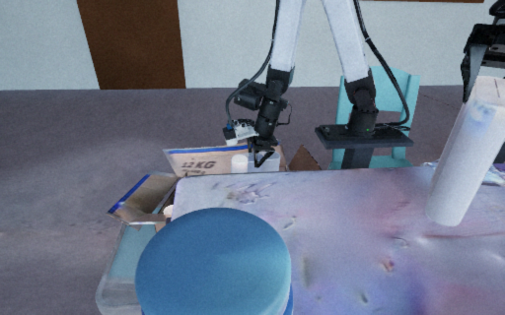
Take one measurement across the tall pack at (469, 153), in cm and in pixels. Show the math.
True size ≈ 22.7 cm
Edge pixels: (440, 224), (502, 78)
Size in the image = √((502 − 440)² + (224 − 78)²) = 159 px
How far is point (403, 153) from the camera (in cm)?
129.5
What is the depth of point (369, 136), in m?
0.71
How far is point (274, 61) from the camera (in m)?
0.68
